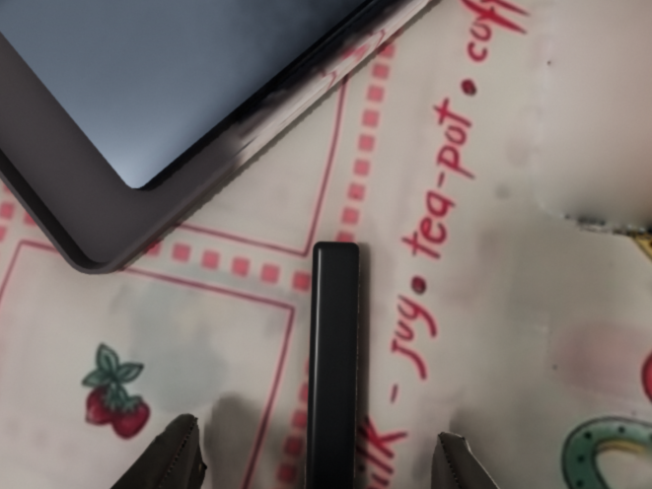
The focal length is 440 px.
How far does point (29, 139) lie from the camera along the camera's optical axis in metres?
0.108

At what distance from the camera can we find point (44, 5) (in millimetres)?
107

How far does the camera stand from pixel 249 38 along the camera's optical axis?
4.23 inches

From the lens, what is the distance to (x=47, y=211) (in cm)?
10.7

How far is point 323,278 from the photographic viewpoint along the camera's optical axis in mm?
100

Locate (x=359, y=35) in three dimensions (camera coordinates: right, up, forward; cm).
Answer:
(0.9, 5.4, 11.3)

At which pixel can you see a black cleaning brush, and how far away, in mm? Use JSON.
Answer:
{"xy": [338, 349], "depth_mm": 99}

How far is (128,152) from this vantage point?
10.5 centimetres

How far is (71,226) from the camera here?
0.107 meters

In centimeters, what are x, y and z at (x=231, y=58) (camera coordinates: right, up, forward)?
(-2.4, 4.6, 10.7)

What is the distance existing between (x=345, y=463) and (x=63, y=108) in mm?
109

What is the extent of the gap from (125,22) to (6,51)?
3.2 centimetres

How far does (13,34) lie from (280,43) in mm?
68

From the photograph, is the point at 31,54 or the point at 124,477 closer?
the point at 124,477

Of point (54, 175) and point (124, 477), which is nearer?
point (124, 477)

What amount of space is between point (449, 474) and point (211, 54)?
106 mm

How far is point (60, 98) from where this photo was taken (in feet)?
0.346

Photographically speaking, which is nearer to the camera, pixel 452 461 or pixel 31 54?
pixel 452 461
